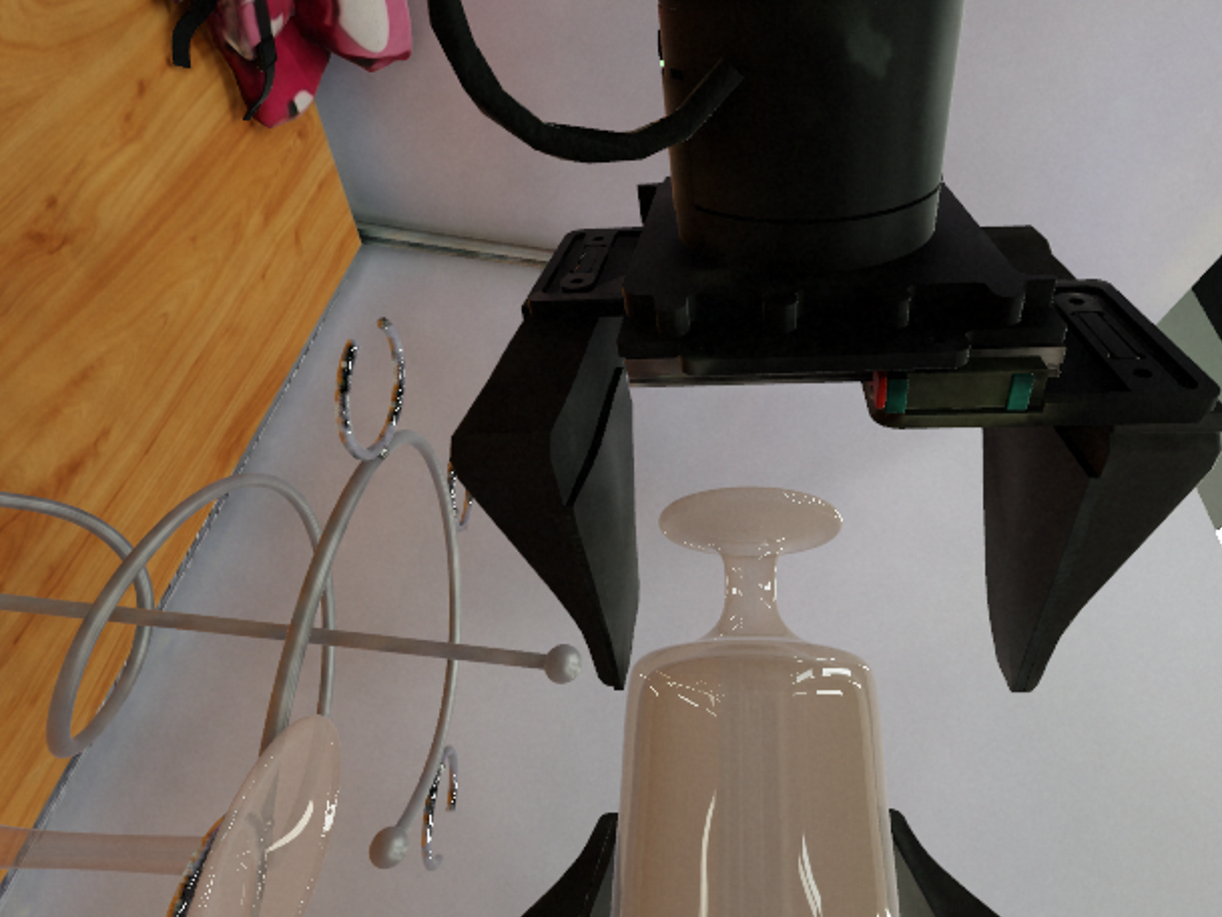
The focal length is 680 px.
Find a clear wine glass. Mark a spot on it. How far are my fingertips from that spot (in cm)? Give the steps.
Where the fingertips would meet: pixel (748, 866), depth ≈ 17.9 cm
Clear wine glass: pixel (713, 845), depth ≈ 14.2 cm
Ahead = object depth - fingertip depth = 14.2 - 17.9 = -3.7 cm
Right of the fingertips ≈ -0.9 cm
Down from the fingertips ≈ -3.1 cm
Distance = √(ahead² + right² + down²) = √((-3.7)² + (-0.9)² + (-3.1)²) = 4.9 cm
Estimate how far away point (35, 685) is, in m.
0.385
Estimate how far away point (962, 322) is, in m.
0.122
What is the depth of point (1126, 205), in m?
0.696
